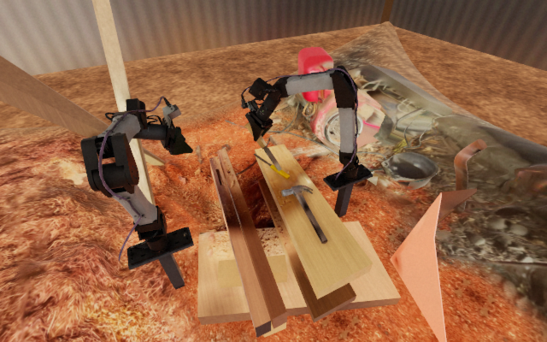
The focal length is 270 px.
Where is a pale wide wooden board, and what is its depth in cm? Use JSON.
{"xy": [328, 274], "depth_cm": 85.3}
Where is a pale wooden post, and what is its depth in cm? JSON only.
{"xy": [120, 91], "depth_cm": 103.0}
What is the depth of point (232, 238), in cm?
98.5
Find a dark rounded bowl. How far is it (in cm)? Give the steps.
Pixel: (421, 169)
Endpoints: (395, 154), (426, 184)
Span in pixels = √((426 - 395)² + (184 - 154)²) = 43 px
Actual span ≈ 23.9 cm
Depth = focal length · actual span / span in pixels = 270 · 23.9 / 43 = 150.1 cm
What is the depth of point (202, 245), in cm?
114.7
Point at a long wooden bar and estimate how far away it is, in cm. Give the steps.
Pixel: (32, 90)
Endpoints: (38, 116), (54, 90)
Span in pixels = √((54 - 38)² + (116 - 90)²) = 31 px
Actual span ≈ 14.3 cm
Depth = focal length · actual span / span in pixels = 270 · 14.3 / 31 = 124.5 cm
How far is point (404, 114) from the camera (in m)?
1.670
